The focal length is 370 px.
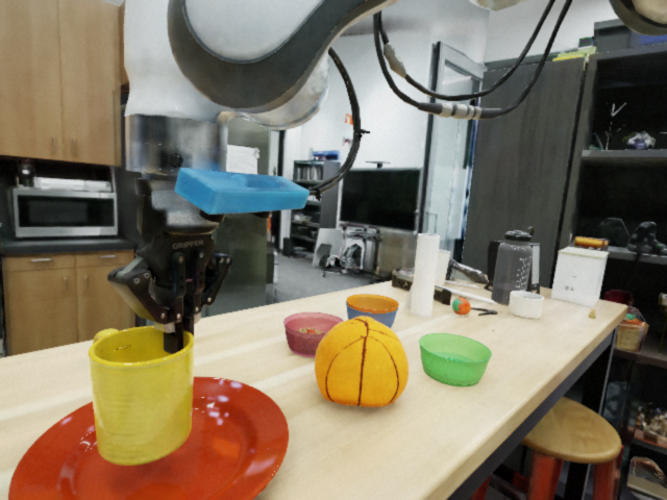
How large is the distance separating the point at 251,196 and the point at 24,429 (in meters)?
0.413

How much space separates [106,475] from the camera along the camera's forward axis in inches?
14.64

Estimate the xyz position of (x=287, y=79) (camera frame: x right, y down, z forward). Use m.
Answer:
(-0.029, -0.105, 0.229)

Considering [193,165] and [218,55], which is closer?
[218,55]

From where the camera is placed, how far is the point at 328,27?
223 millimetres

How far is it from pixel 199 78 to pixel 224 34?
0.035m

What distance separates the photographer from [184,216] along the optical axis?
329 mm

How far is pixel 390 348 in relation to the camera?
20.04 inches

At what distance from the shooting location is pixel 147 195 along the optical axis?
32.5 centimetres

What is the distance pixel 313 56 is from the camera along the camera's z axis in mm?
228

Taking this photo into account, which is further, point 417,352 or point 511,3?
point 417,352

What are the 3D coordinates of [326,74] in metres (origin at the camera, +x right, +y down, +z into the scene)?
(-0.006, -0.143, 0.304)

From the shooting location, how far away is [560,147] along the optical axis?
4.921 feet

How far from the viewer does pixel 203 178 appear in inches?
10.63

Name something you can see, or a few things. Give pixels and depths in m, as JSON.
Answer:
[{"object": "white box", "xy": [584, 286], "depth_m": 1.121}, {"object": "white container", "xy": [528, 303], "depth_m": 0.954}, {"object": "green bowl", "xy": [455, 366], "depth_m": 0.584}, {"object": "orange ball", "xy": [355, 371], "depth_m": 0.487}, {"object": "yellow mug", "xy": [133, 394], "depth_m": 0.311}]

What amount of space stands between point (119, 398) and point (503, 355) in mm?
668

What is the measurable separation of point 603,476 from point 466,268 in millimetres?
690

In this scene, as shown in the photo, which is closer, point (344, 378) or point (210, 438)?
point (210, 438)
